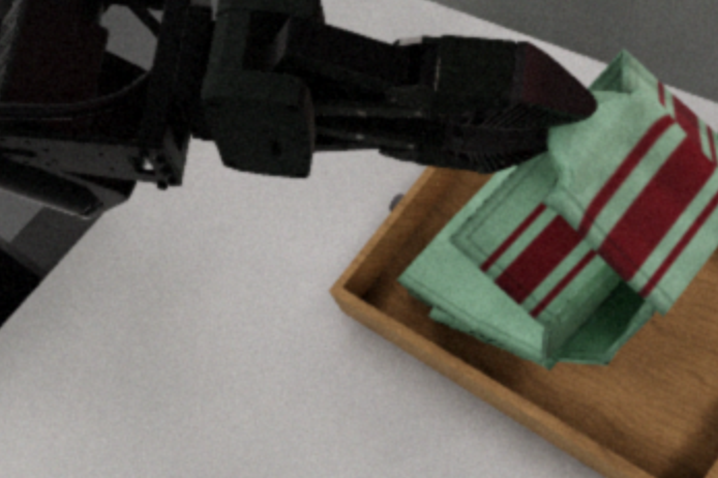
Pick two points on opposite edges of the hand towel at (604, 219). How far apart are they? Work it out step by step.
Real span ≈ 19.3 cm
Endpoints: (483, 341), (703, 121)
Span in pixels = sqrt((703 - 483)^2 + (341 - 121)^2) = 311 px
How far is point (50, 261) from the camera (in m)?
1.429
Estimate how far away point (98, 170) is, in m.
0.362
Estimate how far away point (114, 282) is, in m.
0.721
